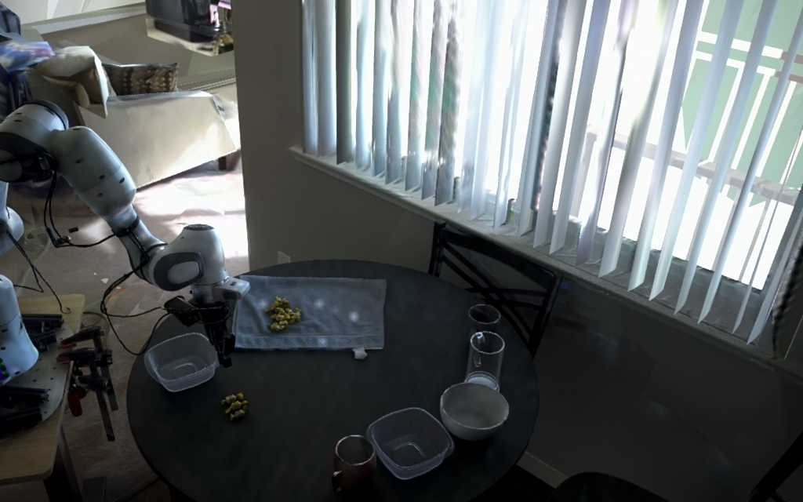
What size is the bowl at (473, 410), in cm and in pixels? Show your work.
Real span: about 16.3 cm
Edge pixels: (440, 411), (508, 411)
Span in pixels = 508 - 440 = 68 px
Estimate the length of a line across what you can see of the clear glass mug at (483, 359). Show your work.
Real span: about 8.4 cm
Edge pixels: (468, 357), (501, 362)
Span in pixels = sqrt((501 - 468)^2 + (362 - 357)^2) = 33 px
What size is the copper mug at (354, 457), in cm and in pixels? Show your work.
Real span: about 12.0 cm
Edge pixels: (352, 492), (356, 435)
Span in pixels = sqrt((356 - 352)^2 + (492 - 435)^2) = 57 px
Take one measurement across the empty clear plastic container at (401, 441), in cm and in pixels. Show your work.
Real span: about 16.5 cm
Edge pixels: (394, 411), (428, 471)
Span in pixels = sqrt((428 - 394)^2 + (471 - 411)^2) = 69 px
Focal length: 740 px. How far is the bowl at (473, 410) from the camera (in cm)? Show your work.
Depth = focal length * real span / span in pixels = 740 * 16.3 / 68 = 177.4 cm
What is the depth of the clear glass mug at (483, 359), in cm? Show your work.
Depth = focal length * real span / span in pixels = 740 * 8.4 / 33 = 188.4 cm
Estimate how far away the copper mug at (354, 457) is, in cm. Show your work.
Depth = focal length * real span / span in pixels = 740 * 12.0 / 57 = 155.8 cm
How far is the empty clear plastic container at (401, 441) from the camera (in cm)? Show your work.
Depth = focal length * real span / span in pixels = 740 * 16.5 / 69 = 177.0 cm
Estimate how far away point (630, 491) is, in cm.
204.2
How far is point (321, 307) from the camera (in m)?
2.19
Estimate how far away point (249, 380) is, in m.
1.92
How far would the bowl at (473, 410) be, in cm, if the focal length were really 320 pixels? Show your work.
Depth = focal length * real span / span in pixels = 320 * 16.3 / 68 = 76.7 cm
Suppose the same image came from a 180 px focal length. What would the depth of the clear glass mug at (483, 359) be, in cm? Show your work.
Depth = focal length * real span / span in pixels = 180 * 8.4 / 33 = 45.8 cm
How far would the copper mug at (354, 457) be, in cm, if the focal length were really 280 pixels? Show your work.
Depth = focal length * real span / span in pixels = 280 * 12.0 / 57 = 58.9 cm
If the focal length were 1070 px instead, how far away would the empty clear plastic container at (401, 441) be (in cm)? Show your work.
Depth = focal length * real span / span in pixels = 1070 * 16.5 / 69 = 255.9 cm
